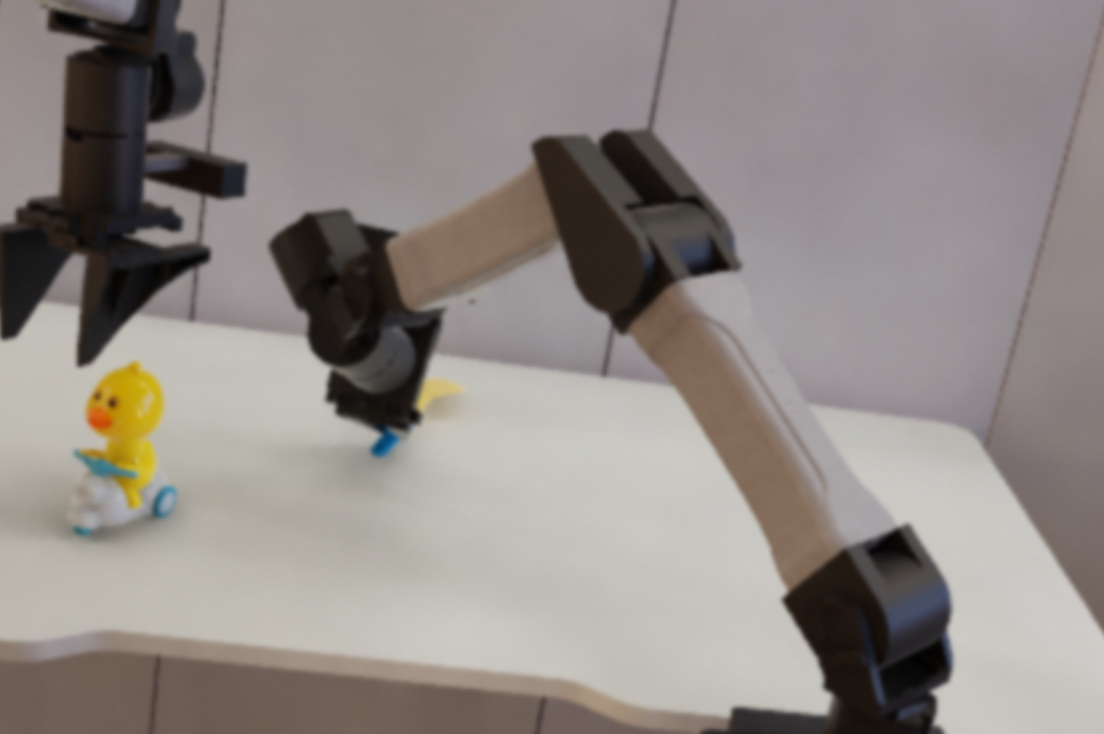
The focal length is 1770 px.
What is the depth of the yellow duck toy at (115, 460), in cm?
130.7
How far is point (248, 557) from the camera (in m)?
1.292
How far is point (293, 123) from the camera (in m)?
1.635
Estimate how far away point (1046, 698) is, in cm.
131.2
